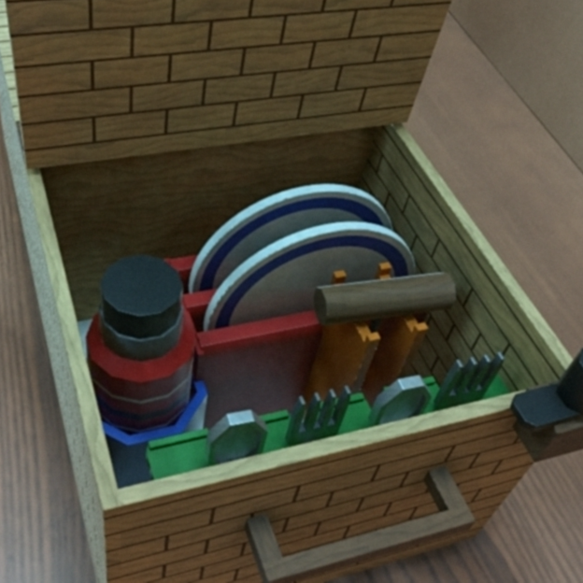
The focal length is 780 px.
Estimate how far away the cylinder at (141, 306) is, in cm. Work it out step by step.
Real size ≈ 3.6 cm
Endpoints: (141, 255), (141, 339)
Apparent size = 339 − 255 = 84 px
Distance = focal length × real size / apparent size = 780 × 3.6 / 84 = 33.4 cm
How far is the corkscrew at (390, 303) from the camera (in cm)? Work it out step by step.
Real size ≈ 6.2 cm
Endpoints: (314, 313), (455, 296)
Apparent size = √((455 − 314)² + (313 − 296)²) = 142 px
Distance = focal length × real size / apparent size = 780 × 6.2 / 142 = 34.1 cm
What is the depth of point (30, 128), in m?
0.323
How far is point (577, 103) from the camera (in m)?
0.609
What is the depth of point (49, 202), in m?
0.378
